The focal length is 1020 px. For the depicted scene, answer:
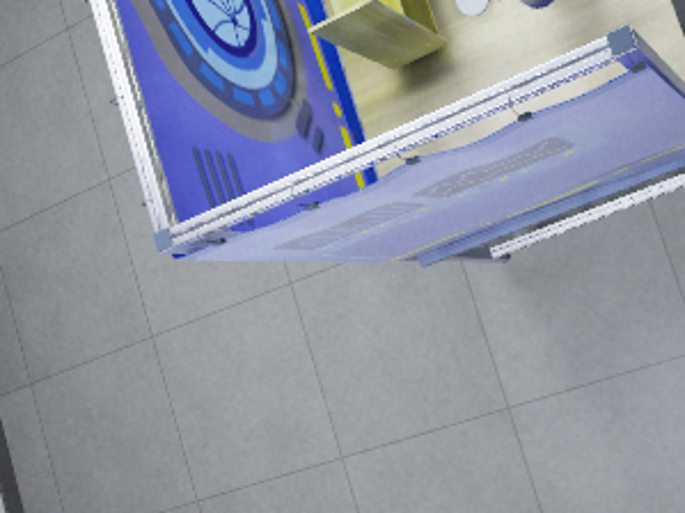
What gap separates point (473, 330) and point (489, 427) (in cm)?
29.7

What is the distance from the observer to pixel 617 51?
129.9cm

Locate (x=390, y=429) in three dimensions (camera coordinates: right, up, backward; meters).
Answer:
(0.153, -0.552, -3.255)

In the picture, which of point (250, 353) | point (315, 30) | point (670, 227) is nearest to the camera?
point (315, 30)

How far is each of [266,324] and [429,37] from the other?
1.449 m

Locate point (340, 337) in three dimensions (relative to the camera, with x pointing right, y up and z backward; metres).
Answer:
(-0.007, -0.265, -3.342)

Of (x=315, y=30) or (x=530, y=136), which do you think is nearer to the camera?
(x=530, y=136)

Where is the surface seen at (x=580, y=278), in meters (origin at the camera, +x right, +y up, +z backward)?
(0.700, -0.064, -2.974)

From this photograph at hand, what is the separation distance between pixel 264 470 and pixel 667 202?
5.236ft

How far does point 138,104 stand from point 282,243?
0.339m

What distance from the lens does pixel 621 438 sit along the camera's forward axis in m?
2.912

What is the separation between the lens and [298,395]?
134.31 inches

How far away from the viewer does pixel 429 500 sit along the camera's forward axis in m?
3.190

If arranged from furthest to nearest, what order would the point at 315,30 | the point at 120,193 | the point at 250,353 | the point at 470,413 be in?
1. the point at 120,193
2. the point at 250,353
3. the point at 470,413
4. the point at 315,30

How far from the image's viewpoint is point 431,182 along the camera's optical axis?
1.650m

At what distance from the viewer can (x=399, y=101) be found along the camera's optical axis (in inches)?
95.59

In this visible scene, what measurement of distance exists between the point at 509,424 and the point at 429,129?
1.825 meters

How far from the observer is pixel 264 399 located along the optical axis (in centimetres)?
347.3

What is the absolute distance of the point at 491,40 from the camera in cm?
232.3

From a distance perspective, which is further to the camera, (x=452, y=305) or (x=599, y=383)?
(x=452, y=305)

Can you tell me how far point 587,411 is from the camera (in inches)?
116.53

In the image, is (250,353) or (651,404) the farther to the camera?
(250,353)

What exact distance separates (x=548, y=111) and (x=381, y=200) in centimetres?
35.0
